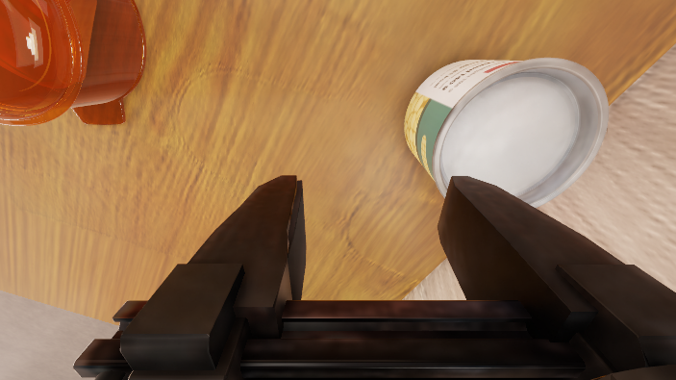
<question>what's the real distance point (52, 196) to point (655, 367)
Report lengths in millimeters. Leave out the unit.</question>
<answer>283</answer>
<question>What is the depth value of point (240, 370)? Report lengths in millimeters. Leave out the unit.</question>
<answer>37</answer>
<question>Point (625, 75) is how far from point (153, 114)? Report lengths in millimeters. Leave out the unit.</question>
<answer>276</answer>
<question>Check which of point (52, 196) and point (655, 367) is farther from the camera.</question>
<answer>point (52, 196)</answer>
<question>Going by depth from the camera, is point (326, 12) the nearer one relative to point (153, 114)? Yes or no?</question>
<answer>Yes</answer>
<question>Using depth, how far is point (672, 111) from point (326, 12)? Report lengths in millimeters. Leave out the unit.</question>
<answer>177</answer>
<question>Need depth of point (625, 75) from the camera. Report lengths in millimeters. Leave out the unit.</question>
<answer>137</answer>
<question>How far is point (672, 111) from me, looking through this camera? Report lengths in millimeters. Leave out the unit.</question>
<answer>119</answer>
